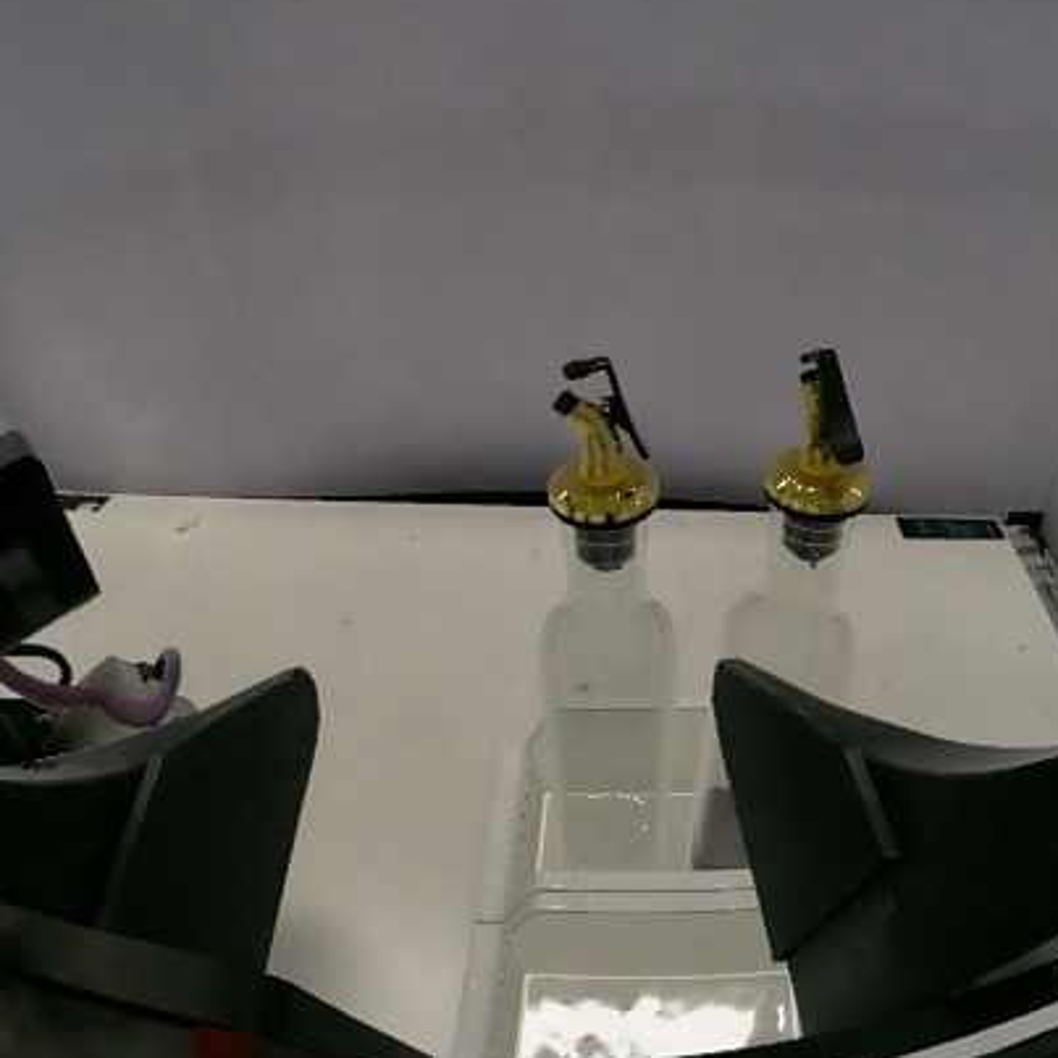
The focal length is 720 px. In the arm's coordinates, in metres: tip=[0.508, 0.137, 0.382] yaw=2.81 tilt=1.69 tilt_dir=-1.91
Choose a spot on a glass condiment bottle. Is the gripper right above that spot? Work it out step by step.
Glass condiment bottle: at (613, 741)
Where the gripper would land: (572, 1018)
Gap right in the image ≈ 0.026 m
Gap up in the image ≈ 0.070 m
Image right, in the arm's axes = (cos(yaw), sin(yaw)) = (cos(2.81), sin(2.81)) = (-0.946, 0.326)
Image up, in the arm's axes = (-sin(yaw), cos(yaw)) = (-0.326, -0.946)
Move = gap right · image right + gap up · image up = 0.026 · (-0.946, 0.326) + 0.070 · (-0.326, -0.946) = (-0.047, -0.058) m
Target = tip + move = (0.508, 0.137) + (-0.047, -0.058) = (0.461, 0.079) m
Distance to move = √((-0.047)² + (-0.058)²) = 0.075 m
Lined up (within 0.02 m)? 0.075 ≥ 0.02, so no
